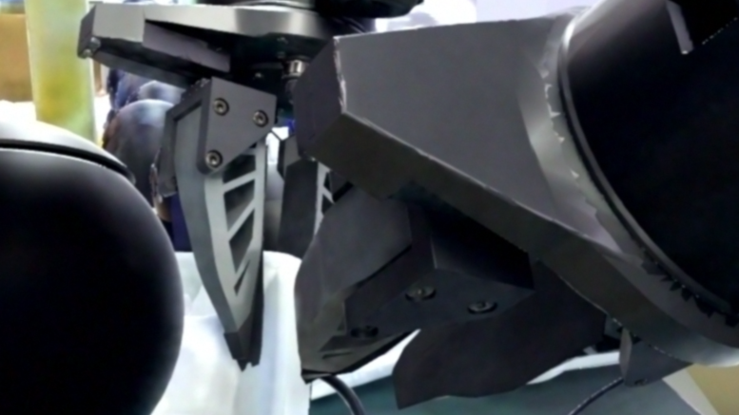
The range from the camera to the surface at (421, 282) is 177 millimeters.
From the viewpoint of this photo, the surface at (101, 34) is 312 millimeters away.
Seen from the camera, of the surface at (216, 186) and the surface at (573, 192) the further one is the surface at (216, 186).
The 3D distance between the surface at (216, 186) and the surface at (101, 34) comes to 62 millimeters.
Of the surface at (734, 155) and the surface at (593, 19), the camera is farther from the surface at (593, 19).
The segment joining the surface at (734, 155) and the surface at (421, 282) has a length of 58 millimeters.
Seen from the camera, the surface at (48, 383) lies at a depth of 196 millimeters.
